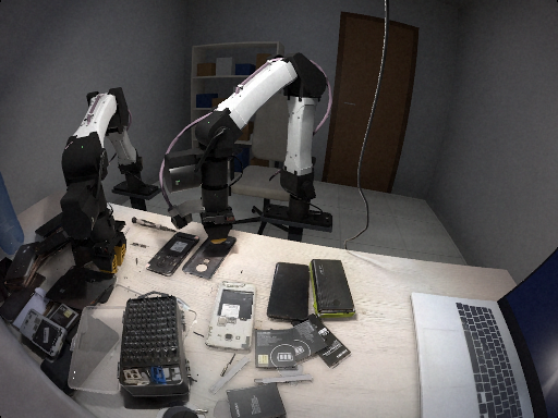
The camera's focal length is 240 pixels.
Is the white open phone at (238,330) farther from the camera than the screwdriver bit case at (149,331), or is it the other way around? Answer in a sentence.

That would be the white open phone.

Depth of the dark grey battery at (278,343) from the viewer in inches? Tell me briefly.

Somewhere near 13.3 inches.

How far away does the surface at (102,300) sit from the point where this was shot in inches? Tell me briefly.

Close to 13.8 inches.

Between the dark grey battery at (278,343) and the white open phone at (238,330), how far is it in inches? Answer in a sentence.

It comes to 2.7 inches.

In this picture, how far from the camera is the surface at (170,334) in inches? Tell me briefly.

Estimated at 11.6 inches.

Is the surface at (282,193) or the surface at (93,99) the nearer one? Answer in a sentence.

The surface at (93,99) is in front.

